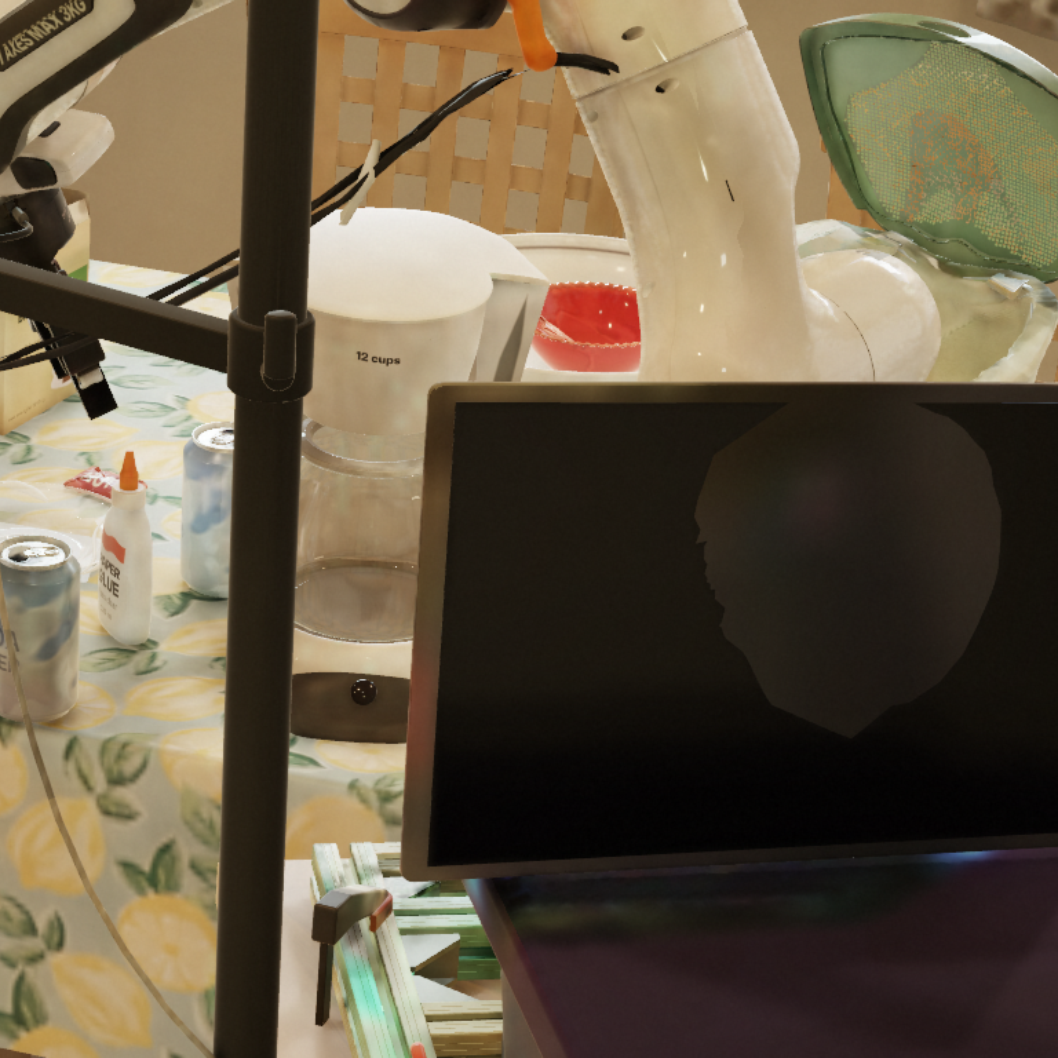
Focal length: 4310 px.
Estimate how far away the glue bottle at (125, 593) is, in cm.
325.6
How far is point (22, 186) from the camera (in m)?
2.85
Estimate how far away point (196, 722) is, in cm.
306.3
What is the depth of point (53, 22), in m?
2.65
